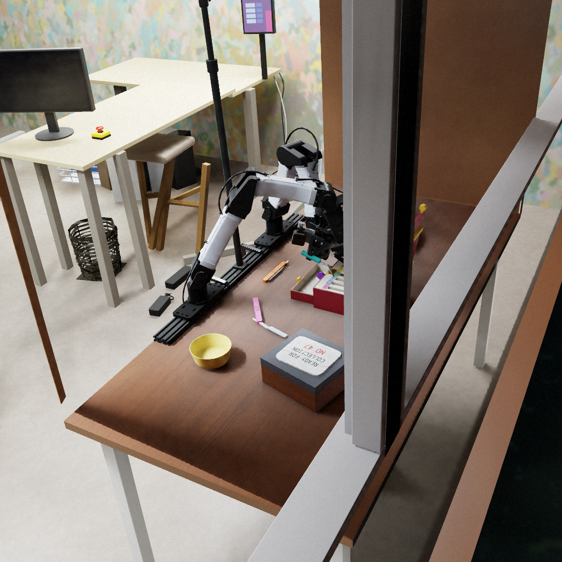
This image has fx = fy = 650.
Can you estimate how far the square block at [322, 387] is from the white label at [305, 347] in meters? Return JSON. Answer: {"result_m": 0.14}
i need the depth for the square block at [322, 387]
[meters] Return JSON. Answer: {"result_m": 1.64}
For this image, determine the depth of the yellow bowl at [200, 349]. [meters] Return JSON. Answer: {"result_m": 1.89}
What's the camera's distance to the white label at [305, 347] in meters? Return JSON. Answer: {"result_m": 1.74}
I'd like the distance from the camera to the spot at pixel [525, 93]. [meters] Return JSON. Answer: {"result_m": 2.30}
am i right that the spot at pixel [101, 350] is further from camera than the spot at pixel [522, 53]
Return JSON. Answer: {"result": true}
